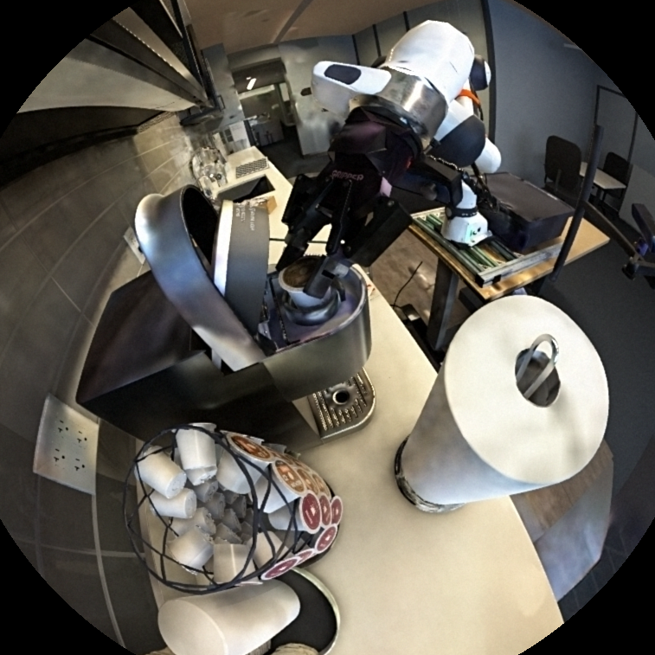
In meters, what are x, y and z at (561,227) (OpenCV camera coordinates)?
(1.046, -0.449, 0.766)

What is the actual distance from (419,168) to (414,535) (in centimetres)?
51.4

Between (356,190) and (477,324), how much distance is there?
0.471ft

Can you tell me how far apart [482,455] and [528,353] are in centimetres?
8.4

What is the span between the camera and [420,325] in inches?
59.44

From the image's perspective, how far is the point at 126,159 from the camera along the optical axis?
0.590 meters

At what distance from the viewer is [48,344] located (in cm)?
23.9

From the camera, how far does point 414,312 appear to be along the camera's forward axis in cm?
157.3

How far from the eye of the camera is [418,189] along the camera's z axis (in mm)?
258

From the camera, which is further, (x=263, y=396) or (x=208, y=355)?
(x=263, y=396)

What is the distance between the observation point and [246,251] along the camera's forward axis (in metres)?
0.166

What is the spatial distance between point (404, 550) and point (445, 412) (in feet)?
1.134

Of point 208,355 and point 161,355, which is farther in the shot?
point 208,355

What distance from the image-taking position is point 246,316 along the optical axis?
0.191 meters

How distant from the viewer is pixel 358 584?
268mm

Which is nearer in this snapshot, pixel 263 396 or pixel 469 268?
pixel 263 396

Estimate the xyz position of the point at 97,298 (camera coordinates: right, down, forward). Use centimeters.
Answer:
(-48.8, -6.1, 39.9)
